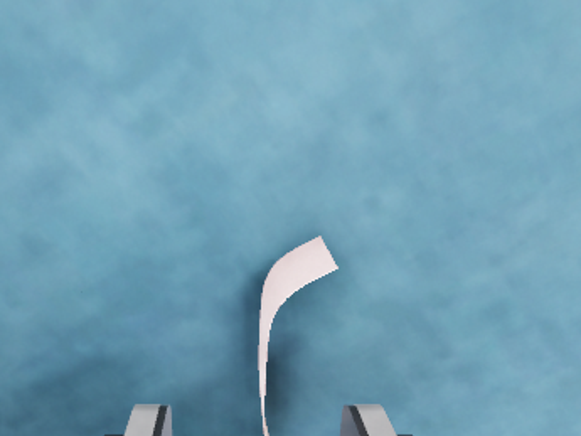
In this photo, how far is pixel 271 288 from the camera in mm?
102

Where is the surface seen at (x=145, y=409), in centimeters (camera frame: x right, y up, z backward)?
(-2.8, -3.7, -8.0)

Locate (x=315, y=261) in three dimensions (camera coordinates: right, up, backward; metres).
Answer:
(0.005, -0.010, -0.098)

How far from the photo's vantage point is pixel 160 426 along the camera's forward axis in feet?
0.250

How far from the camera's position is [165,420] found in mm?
79

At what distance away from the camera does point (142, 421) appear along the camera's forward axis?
3.02 inches

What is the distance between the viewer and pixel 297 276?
0.096 meters

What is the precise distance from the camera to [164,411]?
8.0cm

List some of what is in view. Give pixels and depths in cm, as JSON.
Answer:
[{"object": "pink strip", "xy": [302, 263], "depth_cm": 10.0}]

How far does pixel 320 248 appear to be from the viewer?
10.2 cm

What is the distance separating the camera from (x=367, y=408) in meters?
0.086
